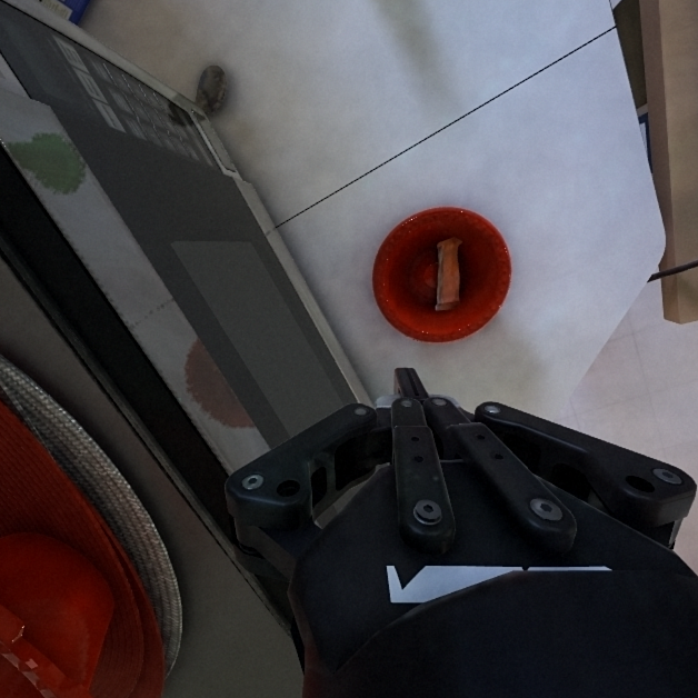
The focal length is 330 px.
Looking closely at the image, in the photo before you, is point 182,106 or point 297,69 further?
point 297,69

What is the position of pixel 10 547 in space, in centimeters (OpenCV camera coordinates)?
(-17.2, 10.1, 16.6)

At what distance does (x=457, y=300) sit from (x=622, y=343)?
102.2 cm

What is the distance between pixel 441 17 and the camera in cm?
33.1

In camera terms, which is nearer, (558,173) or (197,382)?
(197,382)

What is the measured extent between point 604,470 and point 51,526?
25.7cm

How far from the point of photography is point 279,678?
8.75 inches

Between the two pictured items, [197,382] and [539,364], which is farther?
[539,364]

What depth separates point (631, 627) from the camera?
3.1 cm

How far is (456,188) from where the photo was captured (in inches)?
14.84

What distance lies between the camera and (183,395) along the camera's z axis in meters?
0.17

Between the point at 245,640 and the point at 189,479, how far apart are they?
0.13 m

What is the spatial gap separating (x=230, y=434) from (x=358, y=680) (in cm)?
16.4

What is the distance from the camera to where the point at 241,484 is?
0.279ft

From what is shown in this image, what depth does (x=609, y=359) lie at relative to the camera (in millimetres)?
1097

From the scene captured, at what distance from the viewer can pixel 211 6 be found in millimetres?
360

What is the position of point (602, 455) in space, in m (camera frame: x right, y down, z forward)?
(0.074, 0.031, 0.095)
